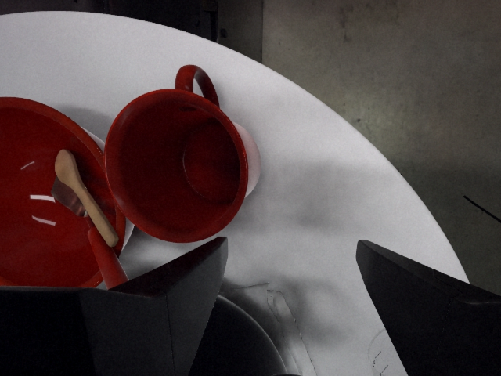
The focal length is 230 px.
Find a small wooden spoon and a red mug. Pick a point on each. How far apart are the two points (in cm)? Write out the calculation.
Small wooden spoon: at (73, 181), depth ≈ 19.4 cm
Red mug: at (185, 160), depth ≈ 21.3 cm
Difference across the image ≈ 9.0 cm
Depth difference = 21.3 − 19.4 = 1.9 cm
Total distance = √(difference across the image² + depth difference²) = √(9.0² + 1.9²) = 9.2 cm
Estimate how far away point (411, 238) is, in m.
0.21
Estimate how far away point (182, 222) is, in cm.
15.9
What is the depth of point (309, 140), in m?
0.20
